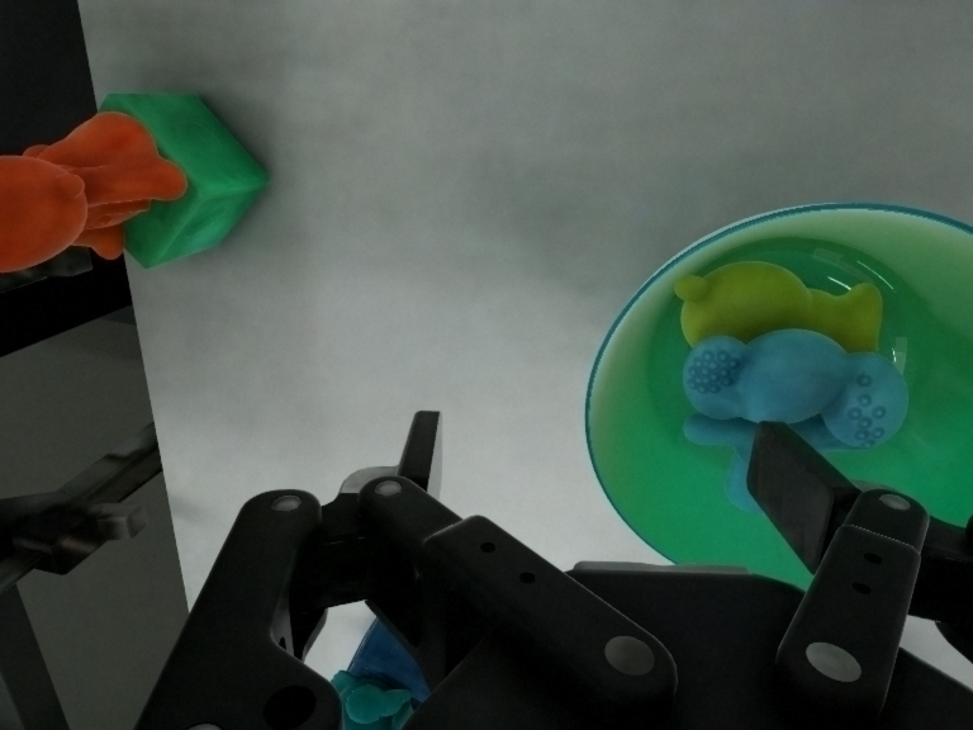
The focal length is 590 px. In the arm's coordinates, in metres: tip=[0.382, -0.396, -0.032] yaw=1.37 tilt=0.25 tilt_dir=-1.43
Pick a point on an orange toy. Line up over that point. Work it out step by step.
Orange toy: at (44, 193)
Going straight down, the gripper lands at: (600, 363)
Offset right in the image ≈ -0.187 m
Offset up in the image ≈ 0.053 m
Image right, in the arm's axes = (cos(yaw), sin(yaw)) = (cos(1.37), sin(1.37)) = (0.199, 0.980)
Image up, in the arm's axes = (-sin(yaw), cos(yaw)) = (-0.980, 0.199)
Move = offset right × image right + offset up × image up = -0.187 × (0.199, 0.980) + 0.053 × (-0.980, 0.199) = (-0.089, -0.173) m
New position = tip + move = (0.382, -0.396) + (-0.089, -0.173) = (0.293, -0.569) m
Length of the move = √((-0.089)² + (-0.173)²) = 0.195 m
Lined up before moving (within 0.02 m)? 0.195 ≥ 0.02, so no
